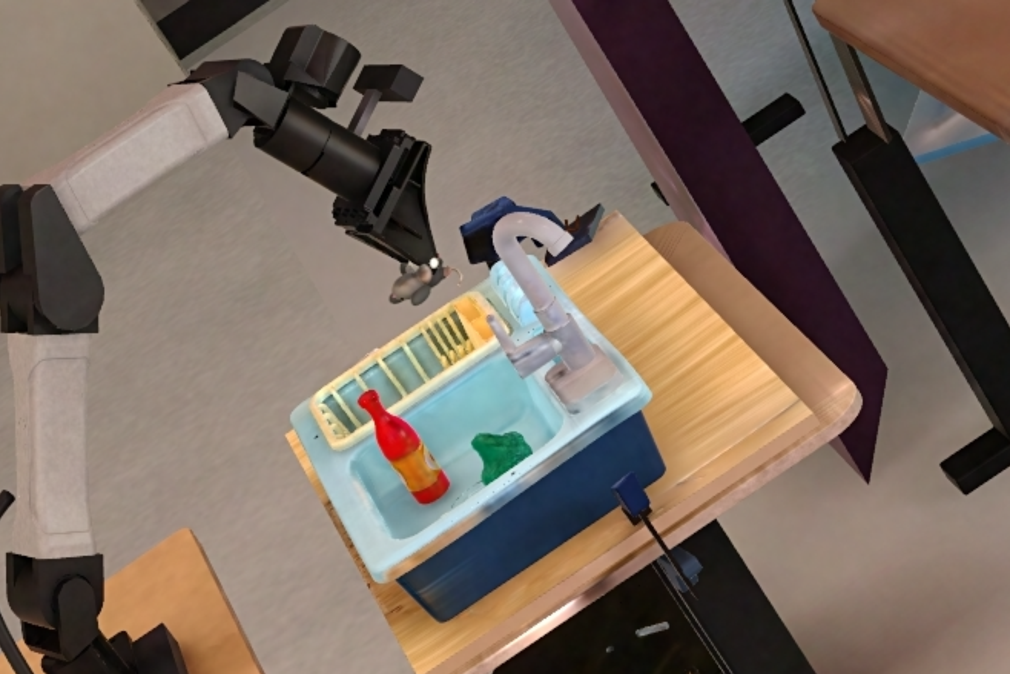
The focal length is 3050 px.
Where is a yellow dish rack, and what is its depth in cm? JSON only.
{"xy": [478, 307], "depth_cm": 273.1}
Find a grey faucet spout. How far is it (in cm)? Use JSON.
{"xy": [548, 313], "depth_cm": 247.2}
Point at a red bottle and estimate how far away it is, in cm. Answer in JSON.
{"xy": [427, 485], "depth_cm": 258.8}
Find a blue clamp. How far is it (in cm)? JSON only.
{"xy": [637, 510], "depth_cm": 240.3}
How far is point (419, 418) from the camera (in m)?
2.634
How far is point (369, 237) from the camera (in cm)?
283.7
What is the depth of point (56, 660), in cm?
266.2
